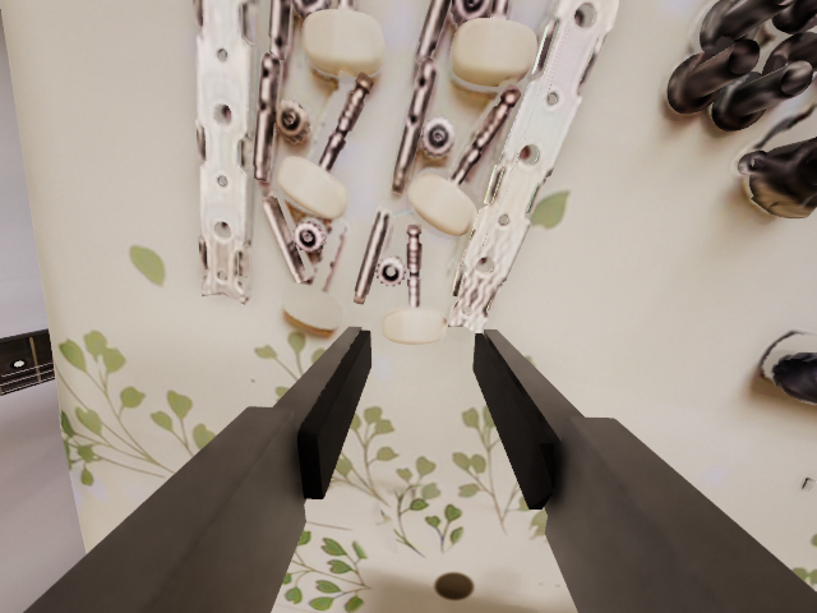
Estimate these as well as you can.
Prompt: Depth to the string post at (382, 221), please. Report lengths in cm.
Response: 8.7

